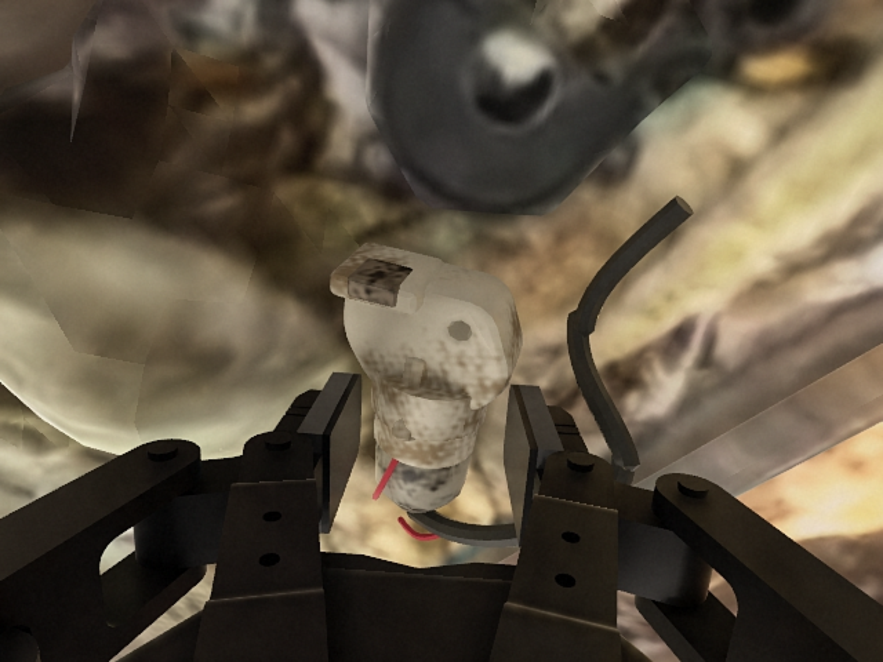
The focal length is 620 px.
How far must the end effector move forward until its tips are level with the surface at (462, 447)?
0.4 inches
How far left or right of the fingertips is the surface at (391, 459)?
left: 0.5 inches
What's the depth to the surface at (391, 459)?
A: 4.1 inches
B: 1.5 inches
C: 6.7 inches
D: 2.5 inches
C
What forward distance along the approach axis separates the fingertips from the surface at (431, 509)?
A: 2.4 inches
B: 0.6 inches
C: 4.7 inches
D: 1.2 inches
B
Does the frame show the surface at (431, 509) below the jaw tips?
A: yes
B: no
A
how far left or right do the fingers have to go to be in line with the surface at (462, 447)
right: 0.3 inches
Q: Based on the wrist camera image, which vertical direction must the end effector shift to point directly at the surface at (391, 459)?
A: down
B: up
A
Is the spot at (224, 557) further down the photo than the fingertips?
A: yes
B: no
A
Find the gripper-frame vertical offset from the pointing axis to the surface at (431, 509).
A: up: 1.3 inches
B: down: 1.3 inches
B
